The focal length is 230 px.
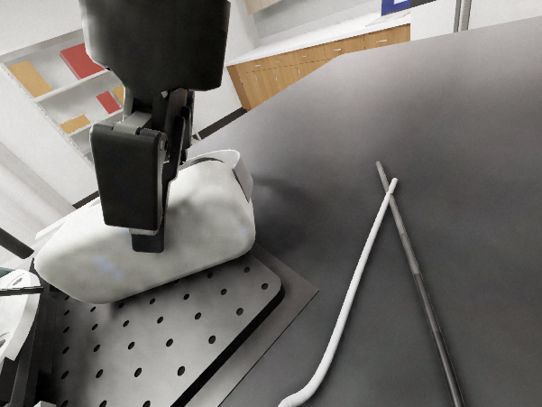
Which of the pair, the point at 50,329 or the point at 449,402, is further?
the point at 50,329

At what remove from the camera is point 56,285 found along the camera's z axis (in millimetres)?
195

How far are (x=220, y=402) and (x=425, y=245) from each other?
17.5cm

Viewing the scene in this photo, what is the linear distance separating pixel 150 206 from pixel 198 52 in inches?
3.35

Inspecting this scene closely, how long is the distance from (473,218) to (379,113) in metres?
0.240

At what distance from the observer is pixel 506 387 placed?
110mm

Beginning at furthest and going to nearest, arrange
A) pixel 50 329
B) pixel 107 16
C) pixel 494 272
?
pixel 50 329 > pixel 494 272 > pixel 107 16

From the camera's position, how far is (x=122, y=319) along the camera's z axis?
20.7cm

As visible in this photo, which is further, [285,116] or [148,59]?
[285,116]

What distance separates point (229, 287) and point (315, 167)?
18.9 cm

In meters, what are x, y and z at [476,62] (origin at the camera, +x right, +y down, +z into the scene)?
(0.336, -0.230, 0.382)

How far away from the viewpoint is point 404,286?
0.159 metres

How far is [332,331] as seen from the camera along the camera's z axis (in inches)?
6.04

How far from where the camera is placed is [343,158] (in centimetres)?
30.3

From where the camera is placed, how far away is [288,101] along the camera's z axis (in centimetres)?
57.6

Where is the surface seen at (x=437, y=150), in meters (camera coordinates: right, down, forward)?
(0.180, -0.057, 0.252)

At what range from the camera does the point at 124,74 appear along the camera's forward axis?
0.388 feet

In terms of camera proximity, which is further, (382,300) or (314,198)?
(314,198)

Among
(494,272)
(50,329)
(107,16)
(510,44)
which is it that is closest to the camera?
(107,16)

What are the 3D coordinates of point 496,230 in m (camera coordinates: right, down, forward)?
(0.160, 0.019, 0.166)

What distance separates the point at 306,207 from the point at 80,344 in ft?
0.783

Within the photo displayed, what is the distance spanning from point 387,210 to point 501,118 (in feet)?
0.596

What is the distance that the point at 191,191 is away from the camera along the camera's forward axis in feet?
0.543
